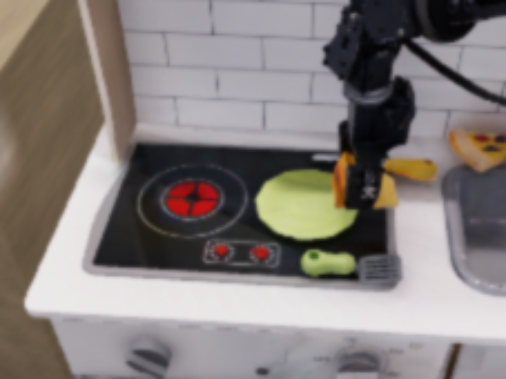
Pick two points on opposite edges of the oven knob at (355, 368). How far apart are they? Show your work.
True span ~ 3.8 cm
Endpoints: (337, 368), (381, 368)
Span in pixels = 381 - 337 = 44 px
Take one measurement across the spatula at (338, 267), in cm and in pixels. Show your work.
True span ~ 8.9 cm
Endpoints: (301, 265), (402, 271)
Span in pixels = sqrt((402 - 301)**2 + (271 - 265)**2) = 101 px
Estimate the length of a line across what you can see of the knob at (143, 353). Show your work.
True span ~ 3.9 cm
Endpoints: (127, 347), (169, 363)
Span in pixels = sqrt((169 - 127)**2 + (363 - 347)**2) = 45 px
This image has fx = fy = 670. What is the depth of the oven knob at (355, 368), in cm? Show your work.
Distance = focal length * true span / span in pixels = 670 * 3.8 / 44 = 57.9 cm
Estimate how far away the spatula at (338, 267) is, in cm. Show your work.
Distance = focal length * true span / span in pixels = 670 * 8.9 / 101 = 59.0 cm
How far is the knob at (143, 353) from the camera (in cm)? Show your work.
Distance = focal length * true span / span in pixels = 670 * 3.9 / 45 = 58.1 cm
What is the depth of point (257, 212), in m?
0.645
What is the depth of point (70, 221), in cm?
63.9
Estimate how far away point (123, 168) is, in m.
0.695
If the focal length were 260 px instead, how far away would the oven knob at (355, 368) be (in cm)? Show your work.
Distance = focal length * true span / span in pixels = 260 * 3.8 / 44 = 22.5 cm
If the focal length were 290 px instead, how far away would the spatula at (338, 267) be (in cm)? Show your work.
Distance = focal length * true span / span in pixels = 290 * 8.9 / 101 = 25.6 cm
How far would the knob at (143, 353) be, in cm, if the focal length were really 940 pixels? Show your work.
Distance = focal length * true span / span in pixels = 940 * 3.9 / 45 = 81.5 cm
